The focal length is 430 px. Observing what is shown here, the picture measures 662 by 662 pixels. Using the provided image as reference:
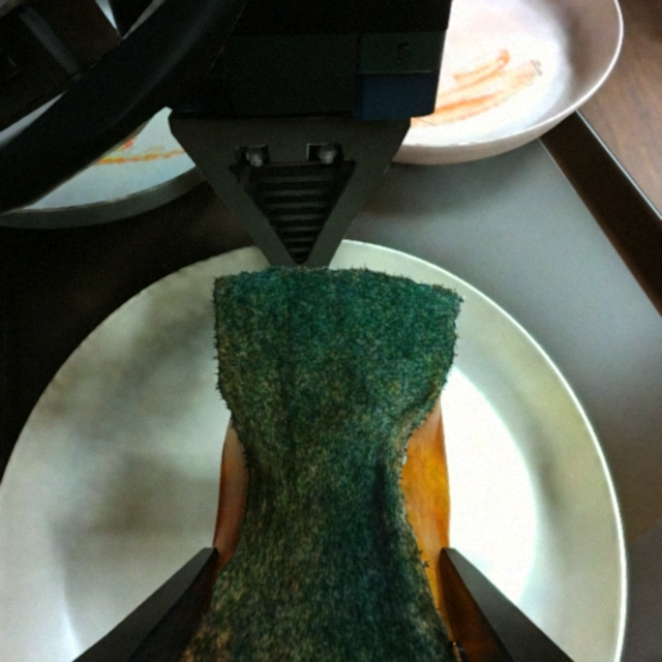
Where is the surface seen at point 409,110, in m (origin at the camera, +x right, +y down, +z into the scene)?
(0.018, -0.050, 0.097)

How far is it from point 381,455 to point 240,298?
43 millimetres

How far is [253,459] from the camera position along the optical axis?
85 millimetres

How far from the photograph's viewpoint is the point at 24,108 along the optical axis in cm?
12.0

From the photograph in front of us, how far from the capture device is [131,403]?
158 millimetres

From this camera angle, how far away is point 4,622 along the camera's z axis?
0.379ft

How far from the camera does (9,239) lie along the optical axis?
0.19 metres

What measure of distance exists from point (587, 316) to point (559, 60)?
0.483ft

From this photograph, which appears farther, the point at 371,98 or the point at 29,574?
the point at 29,574

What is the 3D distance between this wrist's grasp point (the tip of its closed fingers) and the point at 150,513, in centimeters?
8.1

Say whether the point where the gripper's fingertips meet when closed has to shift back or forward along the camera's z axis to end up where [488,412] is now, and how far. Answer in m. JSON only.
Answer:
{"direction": "forward", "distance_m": 0.073}

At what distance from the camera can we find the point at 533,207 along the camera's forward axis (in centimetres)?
21.1

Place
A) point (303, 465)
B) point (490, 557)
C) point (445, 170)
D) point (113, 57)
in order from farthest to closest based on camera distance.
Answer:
point (445, 170), point (490, 557), point (303, 465), point (113, 57)

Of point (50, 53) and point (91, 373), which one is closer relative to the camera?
point (50, 53)

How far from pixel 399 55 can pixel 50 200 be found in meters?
0.17

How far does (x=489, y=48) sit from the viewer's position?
240 mm

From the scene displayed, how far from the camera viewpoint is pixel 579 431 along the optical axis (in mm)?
143

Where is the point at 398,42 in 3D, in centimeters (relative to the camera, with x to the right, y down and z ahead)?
(1.3, -5.6, 8.4)

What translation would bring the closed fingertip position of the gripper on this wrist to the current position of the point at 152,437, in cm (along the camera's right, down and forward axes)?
(-6.4, -1.4, 6.4)

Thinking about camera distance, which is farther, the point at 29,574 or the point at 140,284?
the point at 140,284

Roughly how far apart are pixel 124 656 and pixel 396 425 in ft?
0.18

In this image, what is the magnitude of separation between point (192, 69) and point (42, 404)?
137 millimetres

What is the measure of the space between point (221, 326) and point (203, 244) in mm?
117

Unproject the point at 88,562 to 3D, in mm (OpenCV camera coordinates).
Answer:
(-77, 73, 136)

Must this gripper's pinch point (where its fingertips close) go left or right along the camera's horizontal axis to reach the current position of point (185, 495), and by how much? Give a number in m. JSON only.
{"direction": "left", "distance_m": 0.049}

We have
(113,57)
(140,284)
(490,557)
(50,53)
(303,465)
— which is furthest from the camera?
(140,284)

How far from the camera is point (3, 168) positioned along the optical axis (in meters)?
0.04
